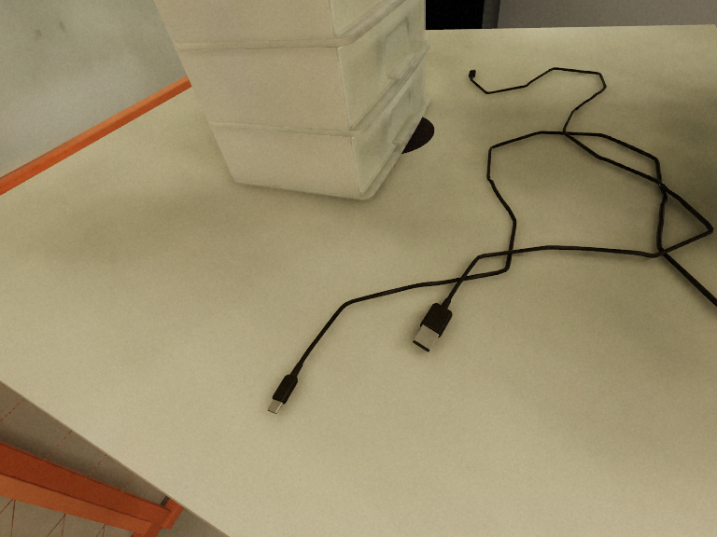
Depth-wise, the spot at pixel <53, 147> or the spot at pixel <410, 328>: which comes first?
spot at pixel <410, 328>

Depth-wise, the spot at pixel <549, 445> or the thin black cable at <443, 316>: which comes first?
spot at pixel <549, 445>

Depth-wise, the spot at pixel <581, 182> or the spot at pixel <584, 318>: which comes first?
spot at pixel <584, 318>

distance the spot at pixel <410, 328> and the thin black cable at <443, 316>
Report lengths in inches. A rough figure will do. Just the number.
1

